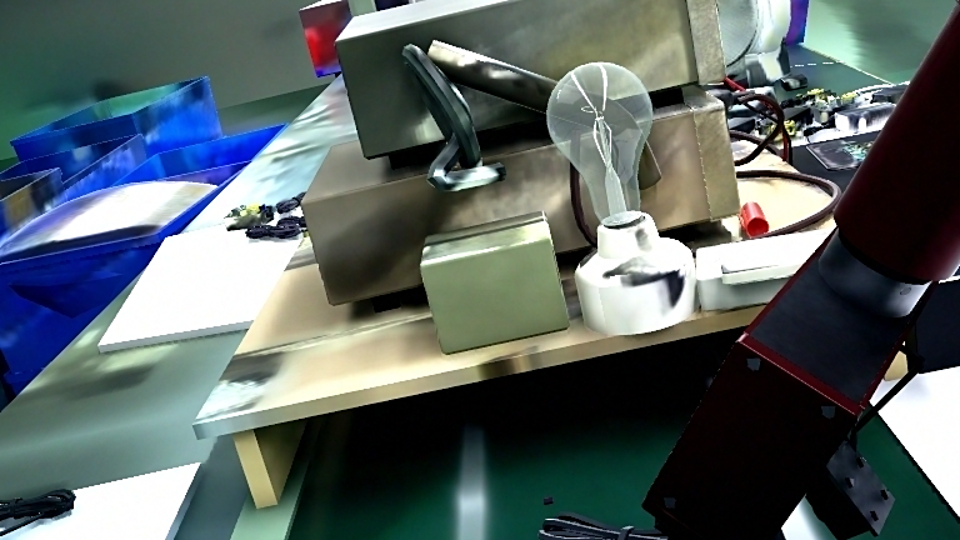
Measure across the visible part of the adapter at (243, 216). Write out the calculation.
True size ≈ 7.5 cm
Edge pixels: (223, 221), (272, 210)
Apparent size = √((272 − 223)² + (221 − 210)²) = 50 px
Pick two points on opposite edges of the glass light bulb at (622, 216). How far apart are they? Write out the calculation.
True size ≈ 18.0 cm
Edge pixels: (592, 62), (646, 332)
Apparent size = √((646 − 592)² + (332 − 62)²) = 275 px
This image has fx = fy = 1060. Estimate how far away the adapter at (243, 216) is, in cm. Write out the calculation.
Distance = focal length × true size / apparent size = 1060 × 7.5 / 50 = 159.0 cm
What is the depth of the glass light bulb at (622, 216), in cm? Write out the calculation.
Distance = focal length × true size / apparent size = 1060 × 18.0 / 275 = 69.4 cm
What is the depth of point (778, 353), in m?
0.34
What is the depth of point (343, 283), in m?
0.84
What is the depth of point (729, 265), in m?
0.70
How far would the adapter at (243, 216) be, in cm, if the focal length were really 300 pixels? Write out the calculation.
Distance = focal length × true size / apparent size = 300 × 7.5 / 50 = 45.0 cm
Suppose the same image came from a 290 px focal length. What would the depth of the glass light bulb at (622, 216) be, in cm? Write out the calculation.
Distance = focal length × true size / apparent size = 290 × 18.0 / 275 = 19.0 cm
